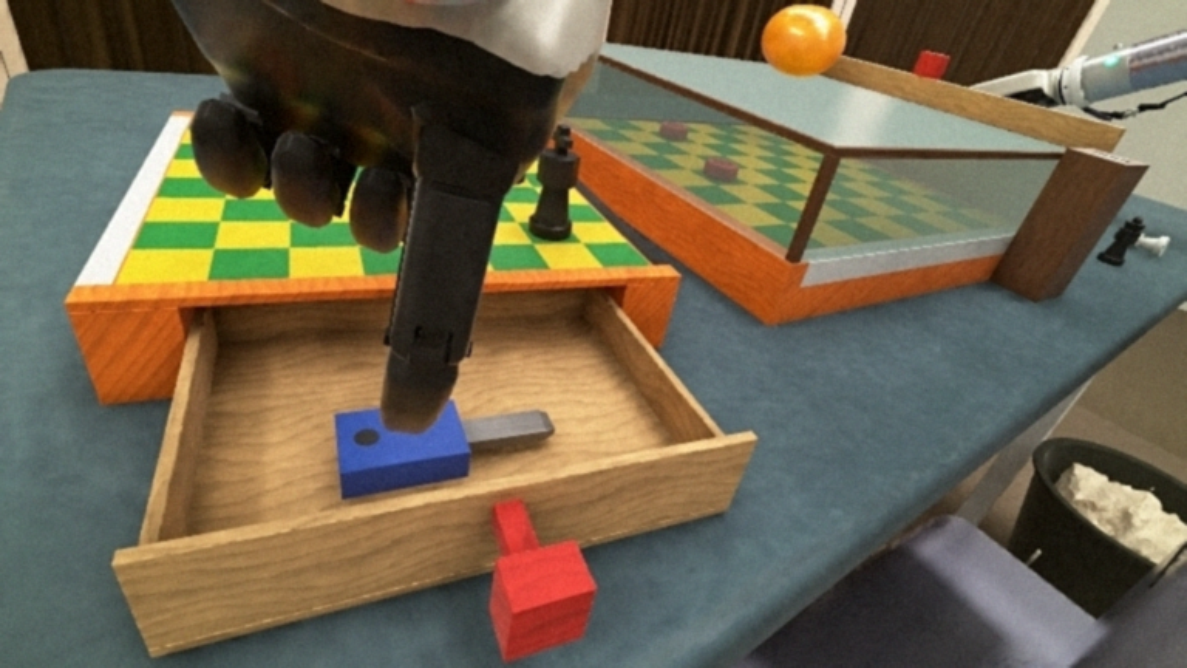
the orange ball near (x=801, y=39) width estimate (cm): 7
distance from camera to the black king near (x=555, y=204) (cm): 28
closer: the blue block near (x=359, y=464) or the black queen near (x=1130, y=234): blue block
